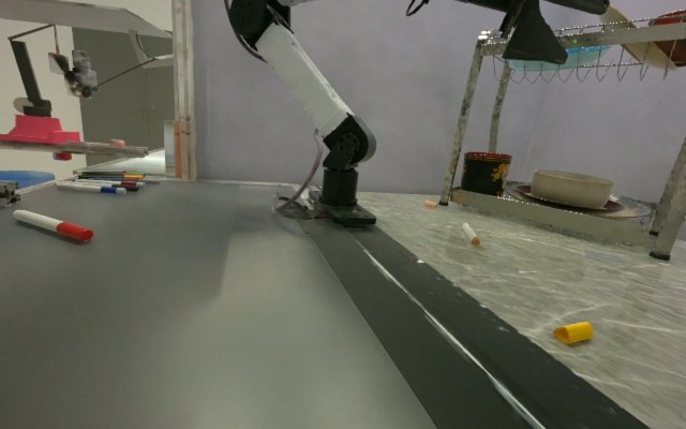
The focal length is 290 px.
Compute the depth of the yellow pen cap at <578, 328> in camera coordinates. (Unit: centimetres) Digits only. 23.0
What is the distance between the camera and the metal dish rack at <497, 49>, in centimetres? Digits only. 62.3
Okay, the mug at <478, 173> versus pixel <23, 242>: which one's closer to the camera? pixel <23, 242>
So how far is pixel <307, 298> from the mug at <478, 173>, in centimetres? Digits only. 58.5
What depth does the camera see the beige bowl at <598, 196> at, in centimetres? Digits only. 57.3
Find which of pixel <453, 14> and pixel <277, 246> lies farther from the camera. pixel <453, 14>
